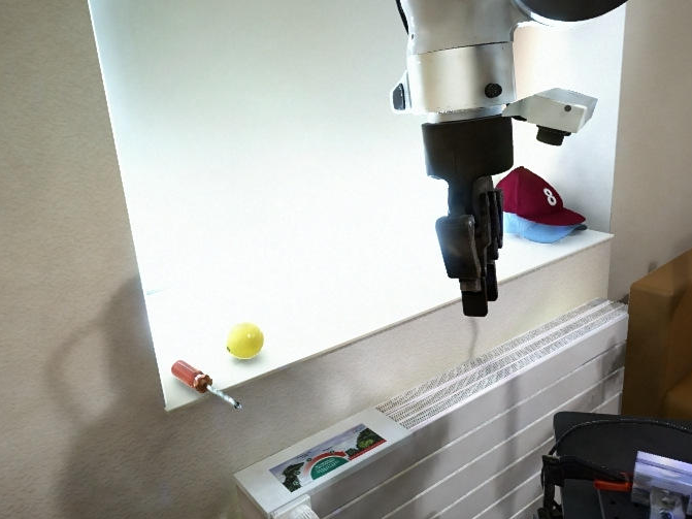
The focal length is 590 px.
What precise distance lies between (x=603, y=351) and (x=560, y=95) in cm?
114.0

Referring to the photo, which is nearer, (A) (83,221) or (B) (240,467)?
(A) (83,221)

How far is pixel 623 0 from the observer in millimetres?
351

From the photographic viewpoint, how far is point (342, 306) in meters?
1.231

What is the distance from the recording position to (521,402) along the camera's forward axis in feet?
4.183

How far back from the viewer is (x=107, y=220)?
0.802 metres

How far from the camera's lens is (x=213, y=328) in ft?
3.857

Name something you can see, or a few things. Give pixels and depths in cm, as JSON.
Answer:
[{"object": "red screwdriver", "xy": [188, 369], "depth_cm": 95.8}, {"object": "yellow lemon", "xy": [244, 333], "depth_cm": 101.0}]

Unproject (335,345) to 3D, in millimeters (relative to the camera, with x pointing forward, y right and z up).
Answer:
(1069, -18, -155)

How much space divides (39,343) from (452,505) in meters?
0.845

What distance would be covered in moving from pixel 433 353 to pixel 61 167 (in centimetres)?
80.1

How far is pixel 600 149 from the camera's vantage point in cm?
153.2

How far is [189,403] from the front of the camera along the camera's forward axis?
921 mm

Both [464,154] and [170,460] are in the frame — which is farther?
[170,460]

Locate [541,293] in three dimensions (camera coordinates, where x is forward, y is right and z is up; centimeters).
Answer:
(143.7, 48.1, -8.4)

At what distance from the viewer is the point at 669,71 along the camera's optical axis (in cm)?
157.1

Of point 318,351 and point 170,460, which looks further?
point 318,351

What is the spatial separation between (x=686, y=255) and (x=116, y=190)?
1.483 metres
